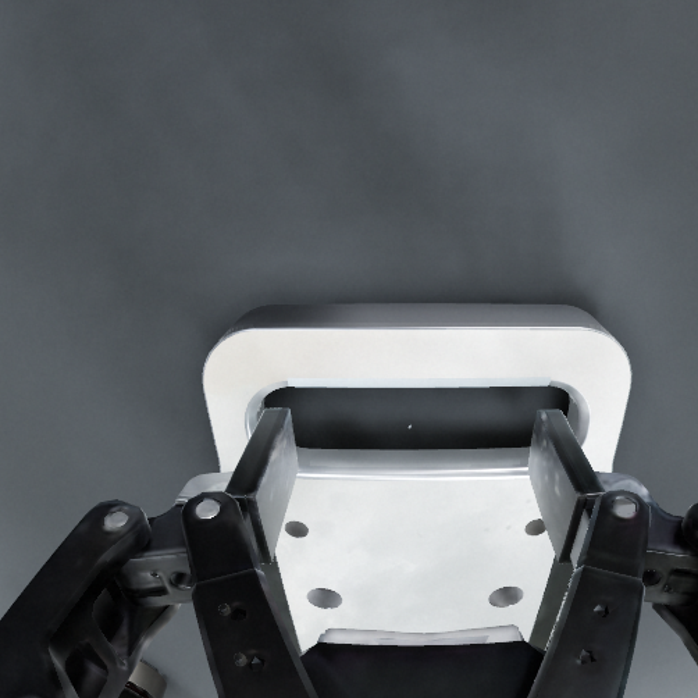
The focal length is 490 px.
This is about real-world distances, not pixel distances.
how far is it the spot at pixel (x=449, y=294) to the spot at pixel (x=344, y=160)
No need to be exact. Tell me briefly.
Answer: My estimate is 5 centimeters.
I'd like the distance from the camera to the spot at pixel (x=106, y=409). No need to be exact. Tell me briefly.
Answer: Roughly 17 centimeters.
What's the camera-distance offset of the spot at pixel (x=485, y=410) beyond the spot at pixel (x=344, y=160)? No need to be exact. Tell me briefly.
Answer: The spot at pixel (x=485, y=410) is 3 centimeters farther back.
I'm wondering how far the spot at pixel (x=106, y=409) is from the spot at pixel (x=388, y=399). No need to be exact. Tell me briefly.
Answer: 11 centimeters
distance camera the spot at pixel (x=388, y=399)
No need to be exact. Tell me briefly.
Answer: Looks like 16 centimeters.
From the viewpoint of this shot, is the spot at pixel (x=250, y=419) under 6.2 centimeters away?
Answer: no
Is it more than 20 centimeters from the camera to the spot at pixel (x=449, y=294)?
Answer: no
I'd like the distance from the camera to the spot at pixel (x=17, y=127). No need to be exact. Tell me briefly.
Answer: The camera is 13 centimeters from the spot at pixel (x=17, y=127).
